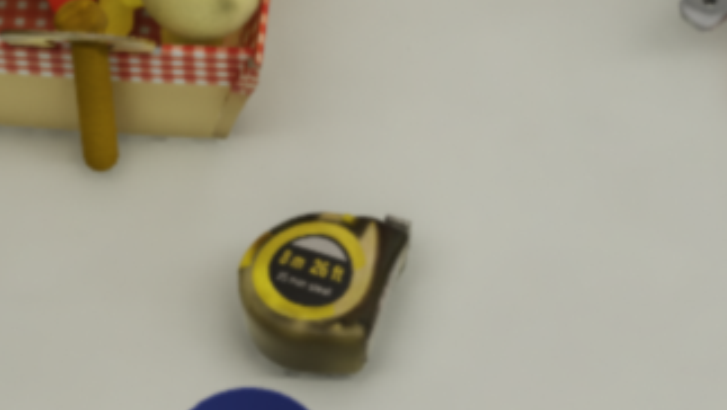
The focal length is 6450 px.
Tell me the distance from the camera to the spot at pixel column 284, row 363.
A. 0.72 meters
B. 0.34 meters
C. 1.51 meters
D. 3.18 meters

D

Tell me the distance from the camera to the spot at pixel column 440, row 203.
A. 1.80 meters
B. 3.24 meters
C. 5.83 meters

B

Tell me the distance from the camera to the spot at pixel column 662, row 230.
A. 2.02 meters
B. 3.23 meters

B

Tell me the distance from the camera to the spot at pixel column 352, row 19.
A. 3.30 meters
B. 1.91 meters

A

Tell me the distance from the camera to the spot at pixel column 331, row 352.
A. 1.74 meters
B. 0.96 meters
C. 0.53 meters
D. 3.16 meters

D

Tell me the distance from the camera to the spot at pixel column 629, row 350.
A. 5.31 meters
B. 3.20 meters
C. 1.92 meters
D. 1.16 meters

B

